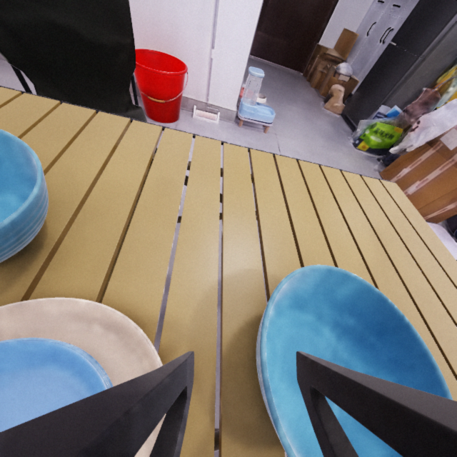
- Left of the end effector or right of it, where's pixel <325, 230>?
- Right.
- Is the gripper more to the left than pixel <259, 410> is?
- Yes.
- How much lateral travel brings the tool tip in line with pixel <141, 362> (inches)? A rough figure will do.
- Left by 3 in.
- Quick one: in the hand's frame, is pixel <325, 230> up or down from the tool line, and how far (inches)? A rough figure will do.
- Up by 3 in.
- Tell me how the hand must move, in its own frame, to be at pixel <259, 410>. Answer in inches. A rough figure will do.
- Right by 1 in, down by 3 in and forward by 2 in.
